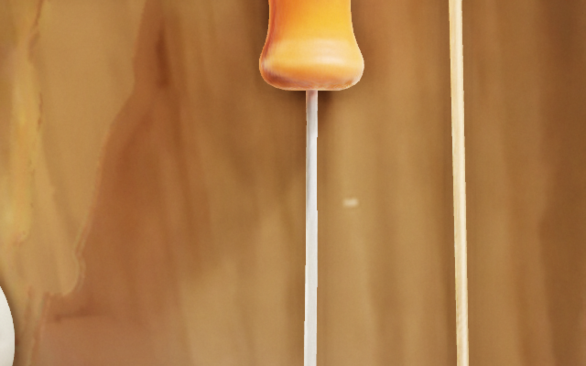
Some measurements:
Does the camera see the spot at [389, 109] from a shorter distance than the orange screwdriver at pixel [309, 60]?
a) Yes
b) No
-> b
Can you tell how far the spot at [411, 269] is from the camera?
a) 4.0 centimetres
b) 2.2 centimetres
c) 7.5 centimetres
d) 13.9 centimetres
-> d
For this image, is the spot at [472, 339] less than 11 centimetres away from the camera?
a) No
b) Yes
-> a
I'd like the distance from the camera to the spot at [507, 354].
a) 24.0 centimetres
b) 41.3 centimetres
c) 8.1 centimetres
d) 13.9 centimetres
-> d
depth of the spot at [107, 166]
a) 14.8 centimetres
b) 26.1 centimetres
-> a
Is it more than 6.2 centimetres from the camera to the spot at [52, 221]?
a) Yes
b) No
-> a
